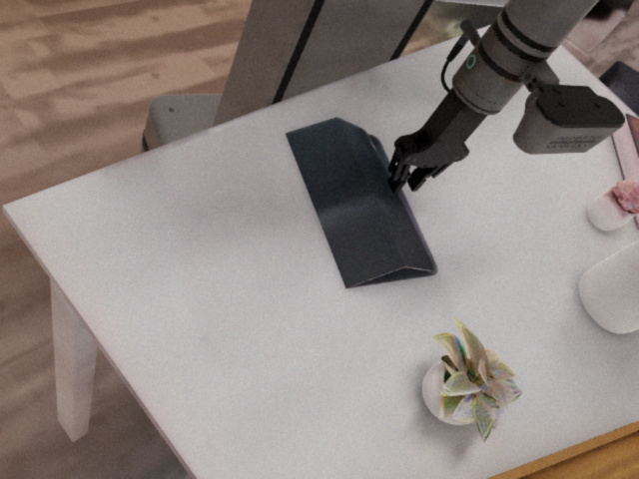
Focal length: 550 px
**Question:** How far away does the wooden tray at 571,452 sit from the point where this was shot? Answer in a sentence.
**Answer:** From the viewpoint of this photo, the wooden tray at 571,452 is 21.2 inches away.

**Question:** The small pink plant at 620,198 — depth? Answer in a sentence.
**Answer:** The z-distance from the camera to the small pink plant at 620,198 is 29.8 inches.

**Question:** i need the depth for the small potted plant at 488,392
Answer in a sentence.
**Answer:** The camera is separated from the small potted plant at 488,392 by 19.3 inches.

